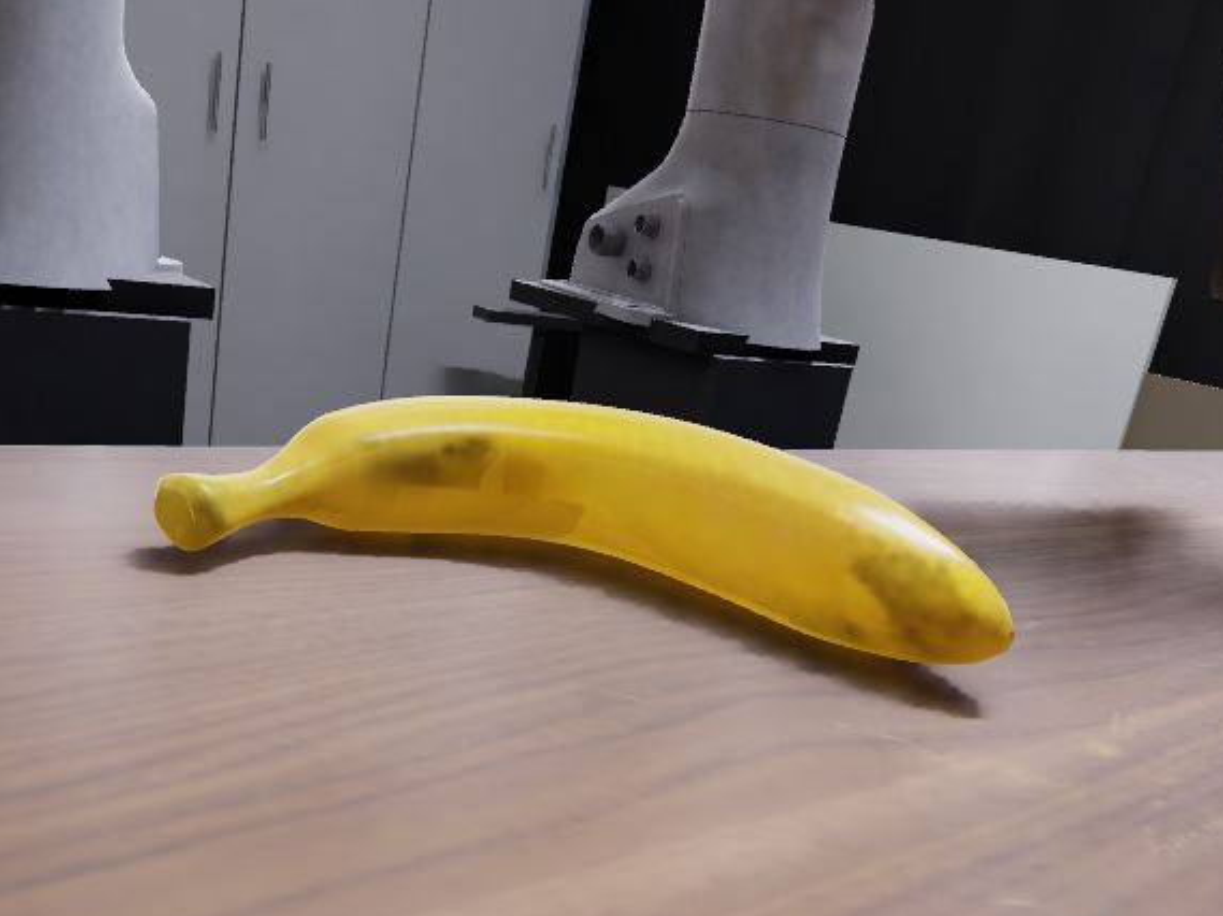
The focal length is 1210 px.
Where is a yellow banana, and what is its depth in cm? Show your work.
Location: (607, 463)
Opposite edges: (271, 458), (979, 568)
Apparent size = sqrt((979 - 271)^2 + (568 - 458)^2) = 716 px
Physical size: about 14.8 cm
Distance = focal length * physical size / apparent size = 1210 * 14.8 / 716 = 25.0 cm
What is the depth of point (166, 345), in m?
0.55
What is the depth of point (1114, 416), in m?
2.23
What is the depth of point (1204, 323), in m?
2.15
